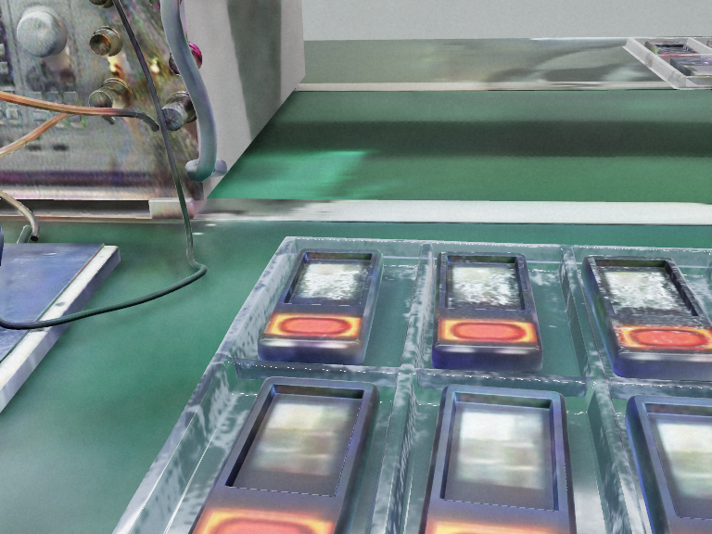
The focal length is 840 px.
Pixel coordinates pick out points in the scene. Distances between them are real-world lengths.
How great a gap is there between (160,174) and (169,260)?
95mm

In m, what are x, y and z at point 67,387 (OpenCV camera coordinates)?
(-0.144, 0.060, 0.418)

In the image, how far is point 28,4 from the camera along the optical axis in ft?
1.934

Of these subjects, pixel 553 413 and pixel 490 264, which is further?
pixel 490 264

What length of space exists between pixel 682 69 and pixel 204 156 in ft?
2.481

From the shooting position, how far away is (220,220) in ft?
2.088

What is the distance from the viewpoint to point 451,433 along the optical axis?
35.1 centimetres

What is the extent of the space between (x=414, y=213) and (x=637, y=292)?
0.207 m

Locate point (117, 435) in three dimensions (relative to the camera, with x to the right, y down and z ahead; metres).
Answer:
(-0.107, 0.076, 0.378)

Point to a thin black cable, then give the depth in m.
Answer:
(146, 71), 0.561 m

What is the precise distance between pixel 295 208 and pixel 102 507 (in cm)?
35.6

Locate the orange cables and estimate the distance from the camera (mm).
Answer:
(21,143), 491 mm

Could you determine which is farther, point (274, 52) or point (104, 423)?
point (274, 52)

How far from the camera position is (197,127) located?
24.17 inches

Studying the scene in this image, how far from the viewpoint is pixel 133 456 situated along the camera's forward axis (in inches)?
14.30

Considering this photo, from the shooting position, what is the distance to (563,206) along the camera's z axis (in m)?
0.644

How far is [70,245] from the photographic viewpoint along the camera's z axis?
0.561 metres

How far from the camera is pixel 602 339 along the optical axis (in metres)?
0.439

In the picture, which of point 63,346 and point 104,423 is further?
point 63,346
